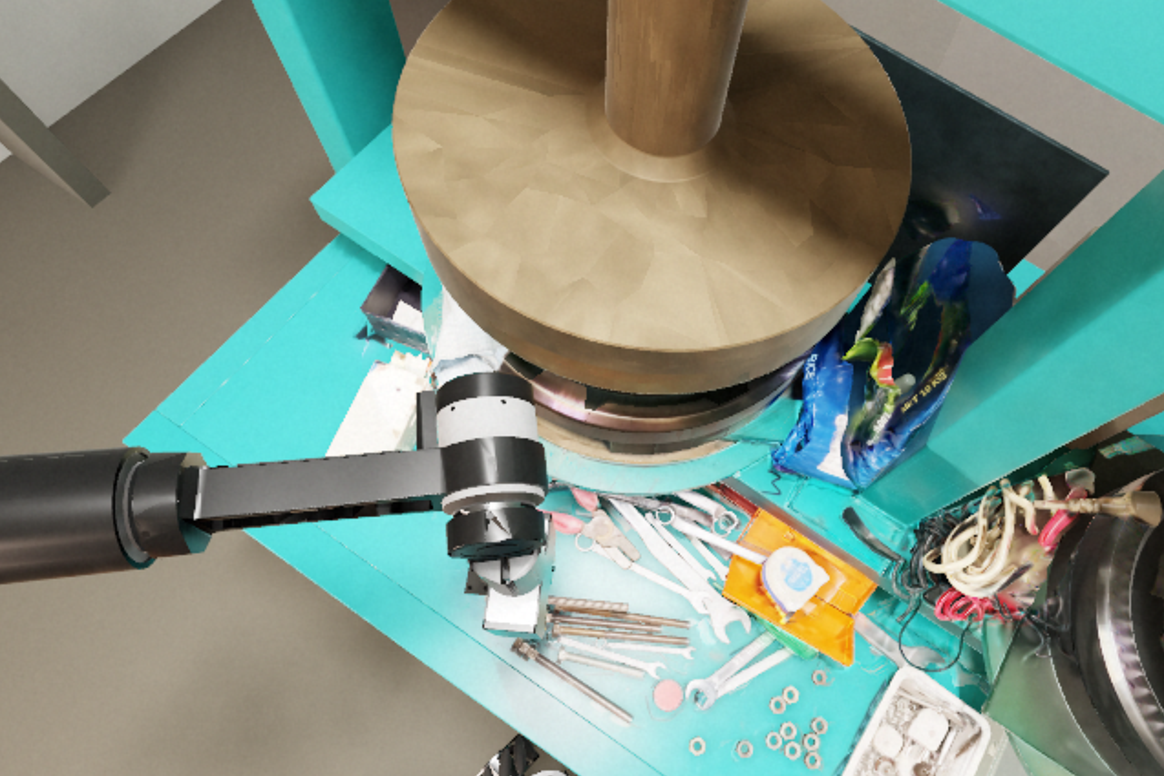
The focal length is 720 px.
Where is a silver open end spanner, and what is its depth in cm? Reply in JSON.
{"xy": [675, 563], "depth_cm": 84.0}
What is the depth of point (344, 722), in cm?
151.0
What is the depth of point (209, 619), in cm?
155.1
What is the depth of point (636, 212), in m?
0.54
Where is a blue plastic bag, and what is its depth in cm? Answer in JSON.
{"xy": [879, 386], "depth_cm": 67.0}
